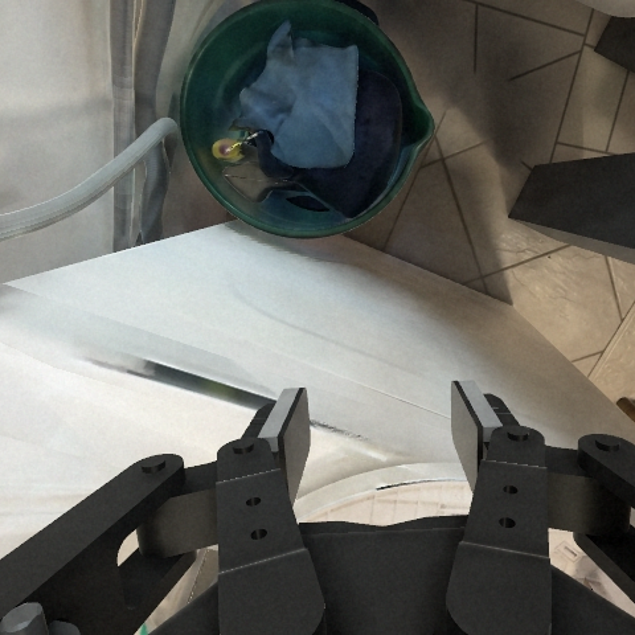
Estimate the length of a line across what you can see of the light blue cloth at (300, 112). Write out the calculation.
True span: about 18.4 cm
Edges: (281, 161), (327, 44)
Apparent span = sqrt((327 - 281)^2 + (161 - 44)^2) = 126 px
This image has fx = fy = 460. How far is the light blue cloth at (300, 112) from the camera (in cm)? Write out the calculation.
Depth = focal length * true span / apparent span = 460 * 18.4 / 126 = 67.2 cm
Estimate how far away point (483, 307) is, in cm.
103.3
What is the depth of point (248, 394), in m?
0.32
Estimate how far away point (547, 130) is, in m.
1.14
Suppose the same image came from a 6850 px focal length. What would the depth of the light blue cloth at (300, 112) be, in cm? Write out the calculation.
Depth = focal length * true span / apparent span = 6850 * 18.4 / 126 = 1000.3 cm
